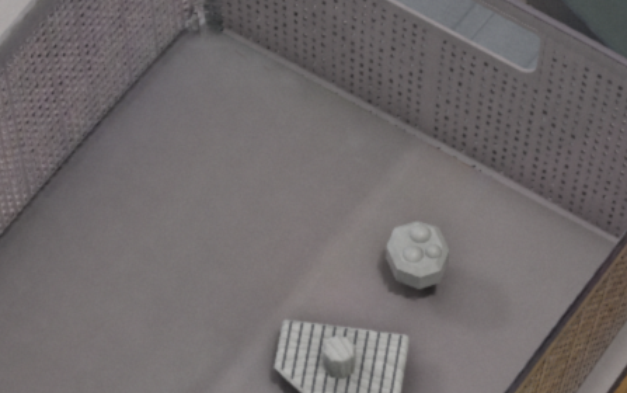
Q1. What's the camera's distance to the grey octagonal block at (408,256)? Round it.
A1. 2.0 metres

Q2. Measure how far the grey octagonal block at (408,256) and the spot at (211,204) are from each other. Round it.
A2. 0.1 metres

Q3. If I'm looking through this camera, how far away is the grooved grey plate at (352,379)? Round it.
A3. 1.9 metres

Q4. Under 3.5 metres from the camera, the spot at (28,204)? (Y/N)
A4. Y

Q5. Find the distance between the spot at (187,51) and the camera. Round it.
A5. 2.1 metres

